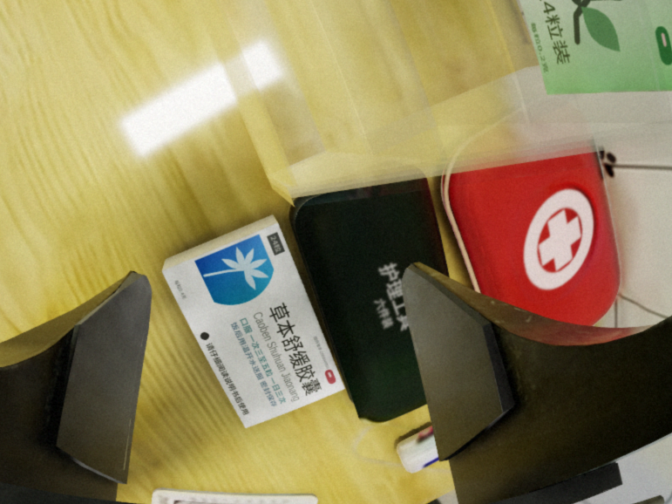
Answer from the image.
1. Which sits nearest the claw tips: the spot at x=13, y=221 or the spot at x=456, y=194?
the spot at x=456, y=194
